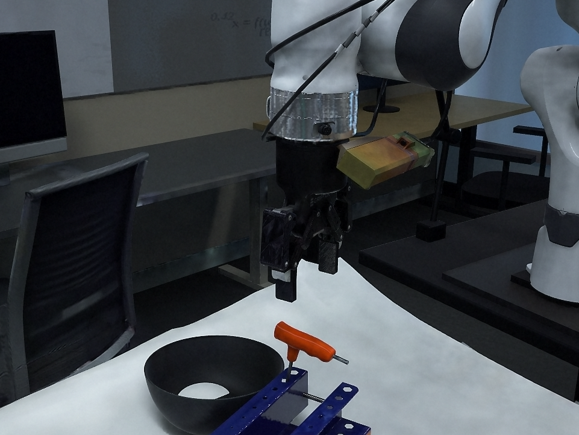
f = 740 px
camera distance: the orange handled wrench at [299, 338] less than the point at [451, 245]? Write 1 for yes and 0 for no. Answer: 1
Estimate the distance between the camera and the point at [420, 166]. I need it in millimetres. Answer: The point at [420, 166] lies at roughly 779 mm from the camera.
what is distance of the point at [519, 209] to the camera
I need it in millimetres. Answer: The point at [519, 209] lies at roughly 1690 mm from the camera.
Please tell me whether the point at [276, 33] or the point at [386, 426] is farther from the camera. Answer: Between the point at [276, 33] and the point at [386, 426], the greater distance from the camera belongs to the point at [386, 426].
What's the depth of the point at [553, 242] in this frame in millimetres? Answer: From the viewpoint of this photo, the point at [553, 242] is 1177 mm away.
